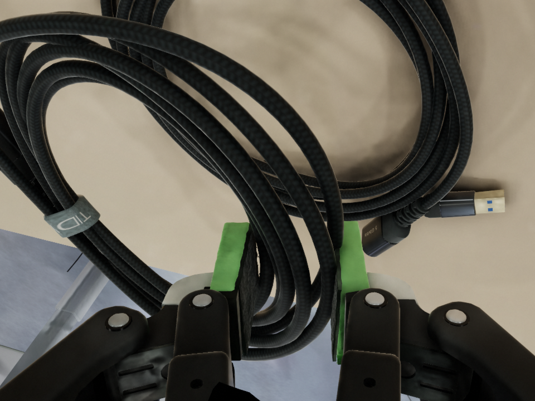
(1) Relative to the TCP, is the black coiled cable at [431, 151] off to the right?
Solution: Yes
(2) How much further along its pointing direction must the tool tip go to reach the level of the black coiled cable at [431, 151] (m)? Reply in plain English.
Solution: Close to 0.051 m.
(3) tell me up or down in the wrist image to point at the black coiled cable at [431, 151]
Reply in plain English.
Solution: Move the hand up.
